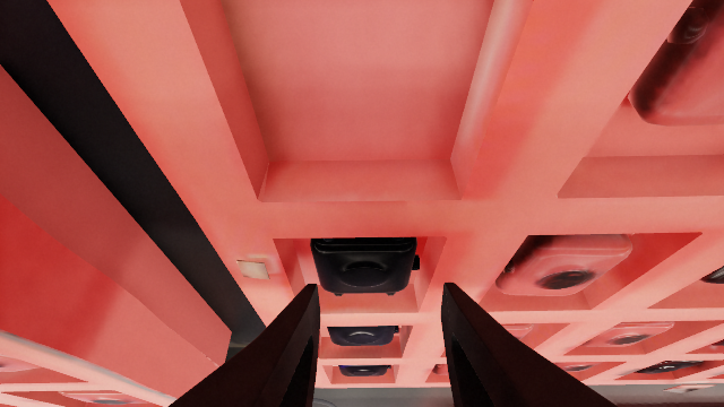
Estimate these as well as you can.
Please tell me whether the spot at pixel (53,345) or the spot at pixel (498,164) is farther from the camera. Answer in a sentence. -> Of the spot at pixel (53,345) and the spot at pixel (498,164), the one with the larger depth is the spot at pixel (53,345).
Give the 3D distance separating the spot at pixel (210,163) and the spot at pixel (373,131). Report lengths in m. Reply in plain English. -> Straight-line distance, the spot at pixel (210,163) to the spot at pixel (373,131): 0.036 meters.
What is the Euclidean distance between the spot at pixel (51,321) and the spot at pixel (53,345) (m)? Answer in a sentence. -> The straight-line distance between the spot at pixel (51,321) and the spot at pixel (53,345) is 0.007 meters.
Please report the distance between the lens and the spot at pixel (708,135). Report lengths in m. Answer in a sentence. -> From the lens, the spot at pixel (708,135) is about 0.086 meters away.
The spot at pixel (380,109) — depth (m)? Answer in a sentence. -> The spot at pixel (380,109) is at a depth of 0.079 meters.
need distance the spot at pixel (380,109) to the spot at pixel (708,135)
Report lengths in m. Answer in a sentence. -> The 3D distance between the spot at pixel (380,109) and the spot at pixel (708,135) comes to 0.079 meters.
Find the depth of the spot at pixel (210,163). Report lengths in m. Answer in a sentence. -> By my estimate, the spot at pixel (210,163) is 0.074 meters from the camera.
